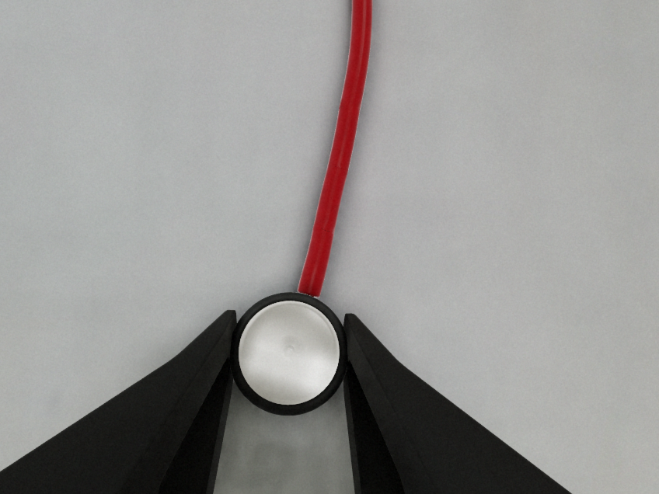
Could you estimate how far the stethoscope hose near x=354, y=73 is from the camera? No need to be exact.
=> 13 cm
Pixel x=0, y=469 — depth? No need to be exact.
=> 12 cm
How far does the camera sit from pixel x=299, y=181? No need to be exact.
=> 14 cm
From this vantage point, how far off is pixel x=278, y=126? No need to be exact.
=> 14 cm
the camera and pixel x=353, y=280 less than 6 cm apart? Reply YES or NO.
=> NO
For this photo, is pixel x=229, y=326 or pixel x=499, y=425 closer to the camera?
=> Pixel x=229, y=326
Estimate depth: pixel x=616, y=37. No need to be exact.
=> 16 cm
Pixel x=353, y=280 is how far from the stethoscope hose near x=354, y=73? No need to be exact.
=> 8 cm
